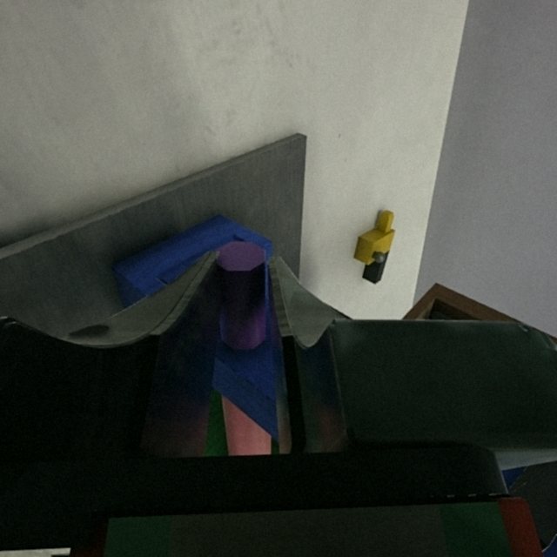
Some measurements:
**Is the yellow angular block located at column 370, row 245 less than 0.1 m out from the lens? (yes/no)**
no

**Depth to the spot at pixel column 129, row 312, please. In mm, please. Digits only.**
87

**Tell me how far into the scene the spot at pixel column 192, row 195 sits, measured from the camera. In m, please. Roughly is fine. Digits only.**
0.18

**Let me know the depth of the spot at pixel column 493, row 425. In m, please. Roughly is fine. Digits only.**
0.03

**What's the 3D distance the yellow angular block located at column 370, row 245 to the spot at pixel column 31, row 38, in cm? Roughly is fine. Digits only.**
28

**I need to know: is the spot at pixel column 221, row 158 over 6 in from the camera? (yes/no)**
yes

